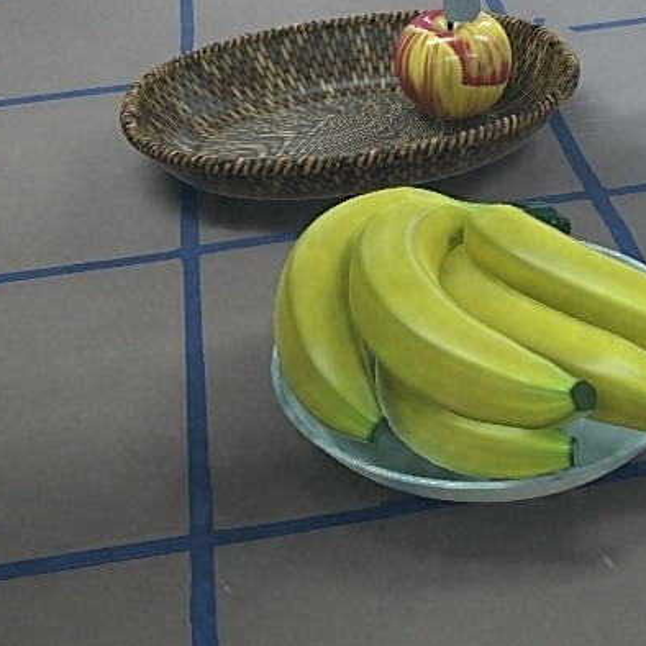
### What distance separates the apple at (451, 89) from the camera?
A: 60.8 cm B: 88.0 cm C: 127.4 cm
B

### How far away does point (115, 66) sit from the point where this was shot?
A: 176.3 cm B: 105.6 cm
B

### please estimate depth for point (138, 0)
A: 116.7 cm B: 35.5 cm C: 64.4 cm
A

### From the camera's point of view, is point (461, 223) or point (576, 471) farther away?
A: point (461, 223) B: point (576, 471)
A

### What's the spatial distance between point (5, 153) and point (461, 223)?
A: 39.3 cm B: 28.0 cm
A

